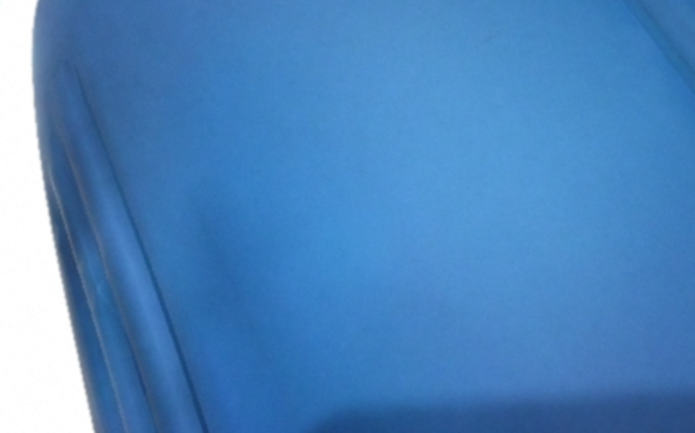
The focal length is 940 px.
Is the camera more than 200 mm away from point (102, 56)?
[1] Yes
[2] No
2
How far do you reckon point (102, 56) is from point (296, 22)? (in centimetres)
2.0 cm
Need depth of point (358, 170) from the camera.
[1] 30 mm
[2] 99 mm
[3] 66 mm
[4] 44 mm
3
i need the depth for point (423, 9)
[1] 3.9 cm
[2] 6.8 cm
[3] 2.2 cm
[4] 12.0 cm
2
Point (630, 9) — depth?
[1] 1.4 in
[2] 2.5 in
2
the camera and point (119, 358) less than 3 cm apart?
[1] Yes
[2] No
2
